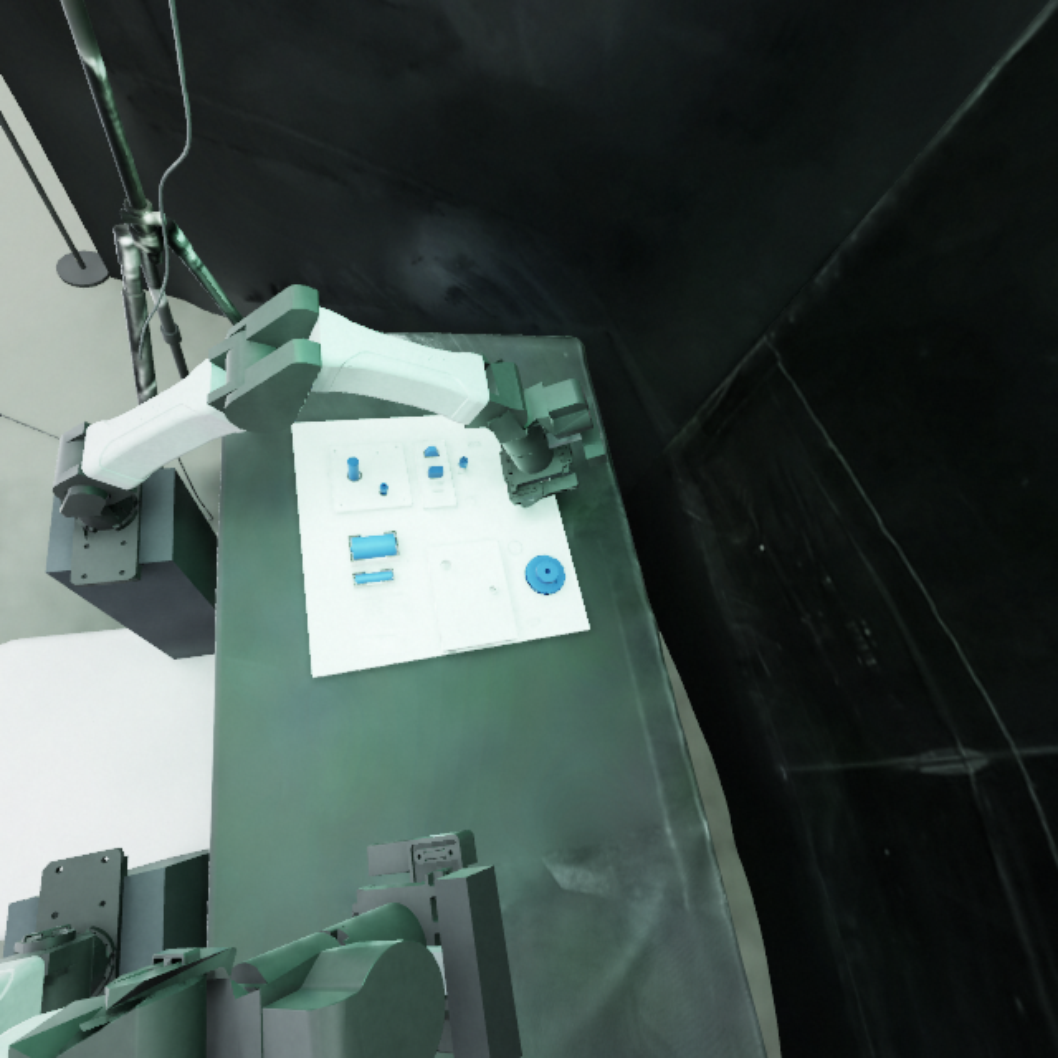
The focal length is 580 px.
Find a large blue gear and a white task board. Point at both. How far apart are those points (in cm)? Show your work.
Large blue gear: at (543, 571), depth: about 85.0 cm
White task board: at (465, 574), depth: about 82.7 cm
Offset in the image plane: about 11.1 cm
Depth offset = 85.0 - 82.7 = 2.3 cm
Total distance = sqrt(offset in the image plane^2 + depth offset^2) = sqrt(11.1^2 + 2.3^2) = 11.3 cm
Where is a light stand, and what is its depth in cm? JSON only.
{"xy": [133, 238], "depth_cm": 77.8}
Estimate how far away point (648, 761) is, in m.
0.798
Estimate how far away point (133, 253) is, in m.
0.794
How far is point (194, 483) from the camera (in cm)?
156.8
